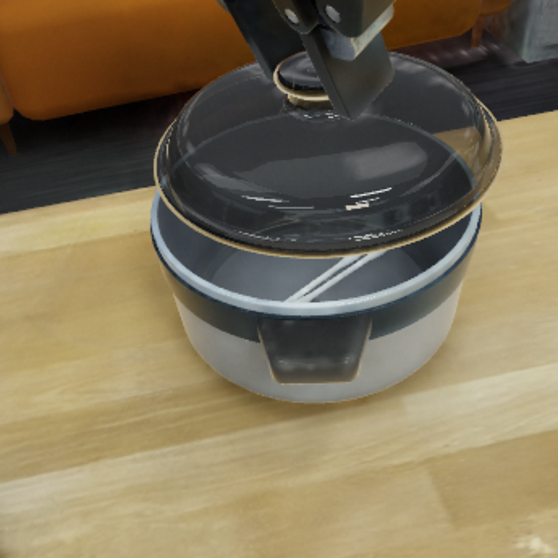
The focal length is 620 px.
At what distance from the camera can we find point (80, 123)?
1.95 meters

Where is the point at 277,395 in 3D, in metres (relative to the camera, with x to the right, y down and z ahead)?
(-0.001, 0.044, 0.233)

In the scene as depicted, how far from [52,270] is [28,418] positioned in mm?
89

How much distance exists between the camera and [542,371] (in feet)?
0.80

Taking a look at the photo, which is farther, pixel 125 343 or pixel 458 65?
pixel 458 65

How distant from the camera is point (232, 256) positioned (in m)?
0.30

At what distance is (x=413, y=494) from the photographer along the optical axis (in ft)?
0.69

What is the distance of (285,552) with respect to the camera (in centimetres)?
20.0

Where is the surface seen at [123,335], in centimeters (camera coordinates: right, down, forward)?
(-6.9, 2.5, 27.3)

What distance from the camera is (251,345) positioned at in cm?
21.5

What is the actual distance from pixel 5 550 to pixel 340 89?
0.19m

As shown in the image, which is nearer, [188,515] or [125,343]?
[188,515]

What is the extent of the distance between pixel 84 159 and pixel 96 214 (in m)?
1.56

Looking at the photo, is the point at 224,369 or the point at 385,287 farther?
the point at 385,287

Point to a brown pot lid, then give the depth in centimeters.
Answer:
(405, 188), 18.5 centimeters

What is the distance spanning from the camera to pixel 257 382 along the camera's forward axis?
23.1cm

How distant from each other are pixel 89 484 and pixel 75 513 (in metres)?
0.01

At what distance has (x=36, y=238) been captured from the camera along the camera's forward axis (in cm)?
32.9
